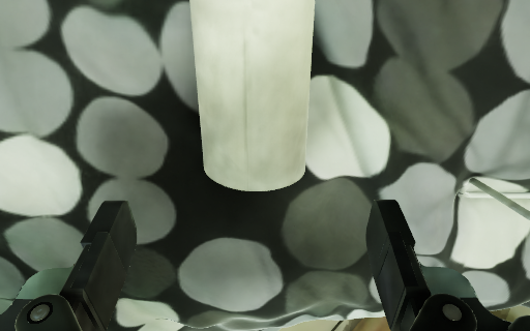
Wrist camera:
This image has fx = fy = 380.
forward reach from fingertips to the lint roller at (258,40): 6 centimetres
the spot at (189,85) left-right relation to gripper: left
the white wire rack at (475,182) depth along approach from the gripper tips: 14 centimetres
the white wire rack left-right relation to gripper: right
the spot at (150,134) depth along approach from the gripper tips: 10 centimetres
